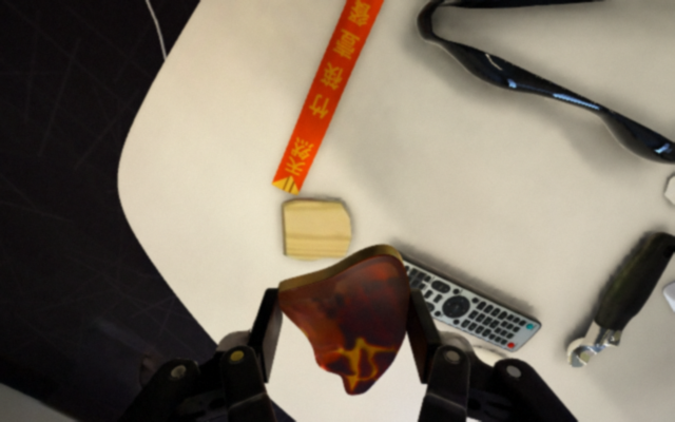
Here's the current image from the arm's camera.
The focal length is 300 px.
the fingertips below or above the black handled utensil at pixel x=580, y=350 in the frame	above
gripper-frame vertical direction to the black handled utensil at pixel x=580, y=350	down
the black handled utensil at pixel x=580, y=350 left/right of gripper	right
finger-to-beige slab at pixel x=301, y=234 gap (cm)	14.7
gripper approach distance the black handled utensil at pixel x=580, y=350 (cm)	14.5
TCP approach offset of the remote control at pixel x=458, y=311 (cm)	12.5
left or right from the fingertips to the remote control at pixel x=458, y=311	right
